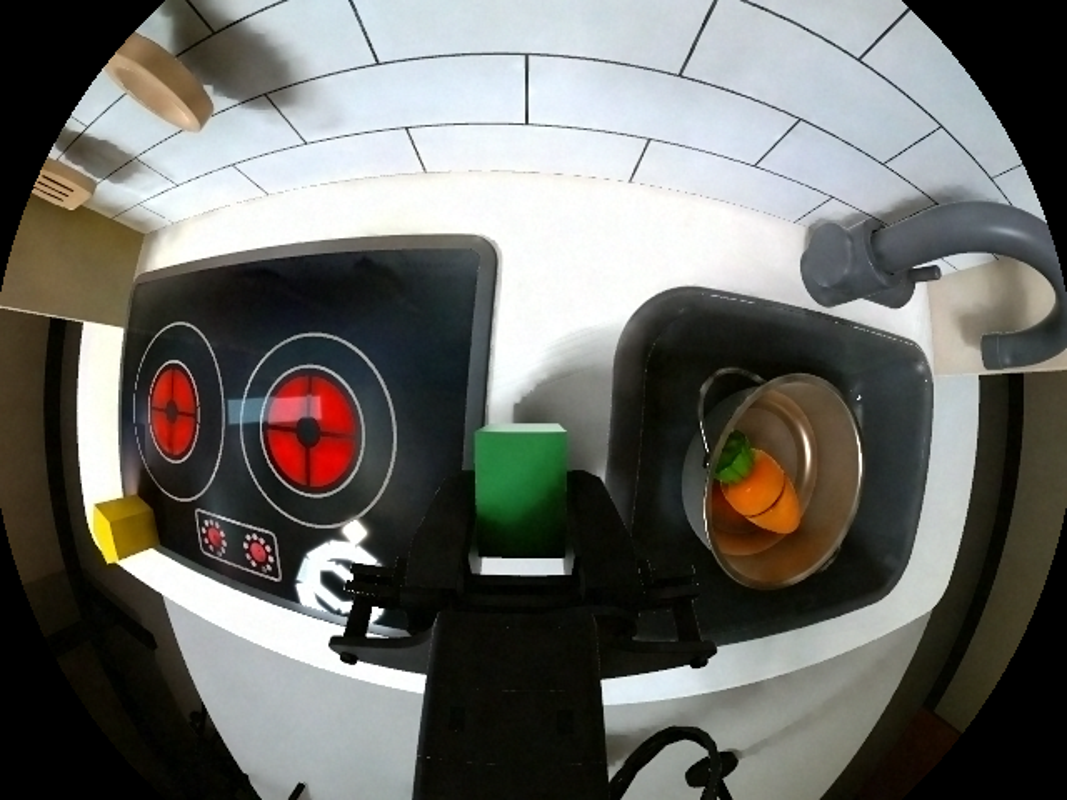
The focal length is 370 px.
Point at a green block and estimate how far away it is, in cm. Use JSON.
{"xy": [530, 477], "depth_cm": 10.3}
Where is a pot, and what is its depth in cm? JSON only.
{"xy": [809, 427], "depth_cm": 20.6}
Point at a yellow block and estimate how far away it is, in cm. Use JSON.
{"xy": [135, 524], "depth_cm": 13.0}
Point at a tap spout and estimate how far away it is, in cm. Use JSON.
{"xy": [919, 249], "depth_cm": 8.2}
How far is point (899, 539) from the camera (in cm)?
16.1
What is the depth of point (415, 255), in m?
0.149
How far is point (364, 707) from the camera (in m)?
0.268
